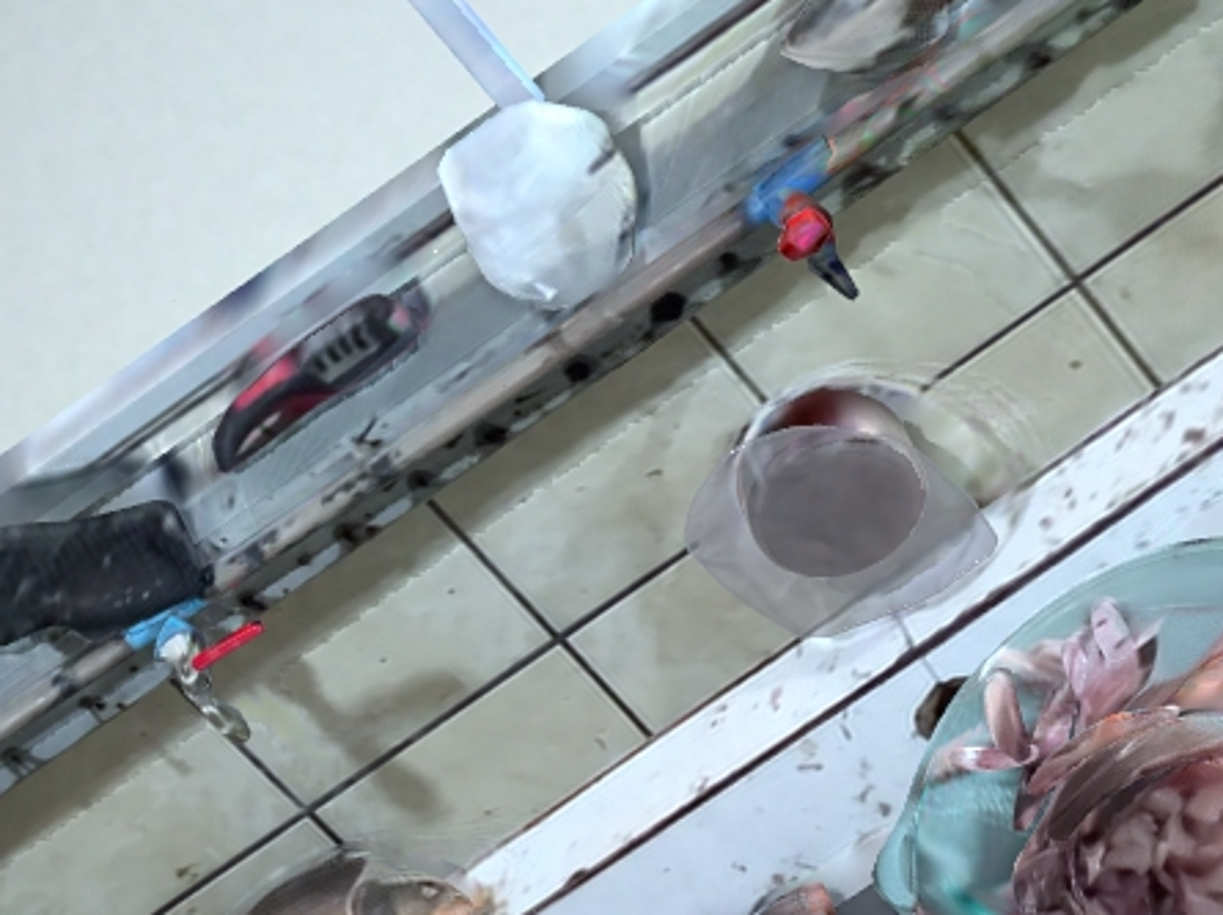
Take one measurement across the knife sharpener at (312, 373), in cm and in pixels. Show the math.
Actual span ≈ 18.2 cm
Edge pixels: (212, 444), (406, 308)
Span in pixels = sqrt((406 - 212)^2 + (444 - 308)^2) = 237 px
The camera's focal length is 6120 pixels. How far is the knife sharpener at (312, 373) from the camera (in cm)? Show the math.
Depth = focal length * actual span / span in pixels = 6120 * 18.2 / 237 = 470.0 cm
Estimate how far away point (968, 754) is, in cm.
471.3
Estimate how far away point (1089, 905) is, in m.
4.546
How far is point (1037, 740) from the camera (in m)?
4.734
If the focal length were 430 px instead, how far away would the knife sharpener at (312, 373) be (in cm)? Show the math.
Depth = focal length * actual span / span in pixels = 430 * 18.2 / 237 = 33.0 cm
